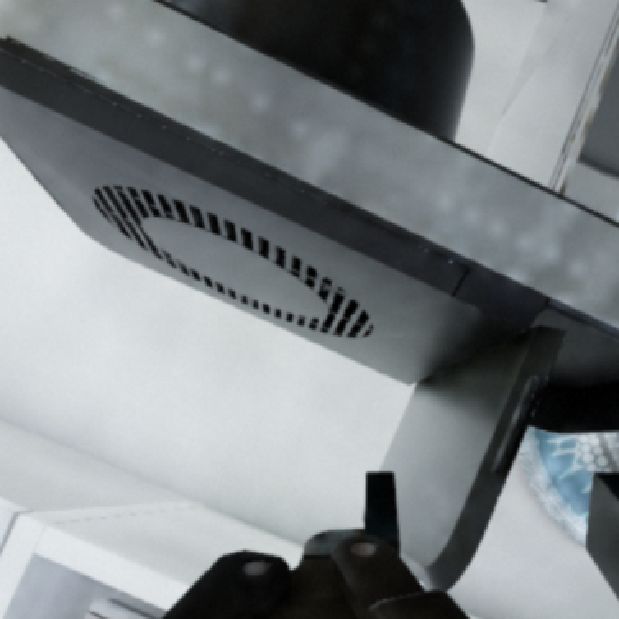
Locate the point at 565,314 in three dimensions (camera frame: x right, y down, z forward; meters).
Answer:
(0.071, 0.002, 0.177)

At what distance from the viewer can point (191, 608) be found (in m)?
0.10

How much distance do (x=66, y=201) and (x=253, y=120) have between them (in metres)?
0.13

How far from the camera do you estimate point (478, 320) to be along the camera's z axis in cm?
19.1

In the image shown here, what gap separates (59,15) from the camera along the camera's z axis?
185 millimetres

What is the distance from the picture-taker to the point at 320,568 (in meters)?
0.12

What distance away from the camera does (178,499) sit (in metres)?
0.73

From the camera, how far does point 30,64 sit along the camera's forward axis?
0.18m

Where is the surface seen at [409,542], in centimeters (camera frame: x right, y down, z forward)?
(3.3, 7.7, 20.5)

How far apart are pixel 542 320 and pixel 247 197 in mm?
142

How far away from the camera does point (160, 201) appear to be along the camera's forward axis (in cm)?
22.1

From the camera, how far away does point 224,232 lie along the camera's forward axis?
0.22 meters

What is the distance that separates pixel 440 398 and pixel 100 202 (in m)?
0.15

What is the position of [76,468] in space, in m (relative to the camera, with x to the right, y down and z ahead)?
(-0.236, 0.167, 0.683)

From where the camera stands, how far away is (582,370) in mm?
300
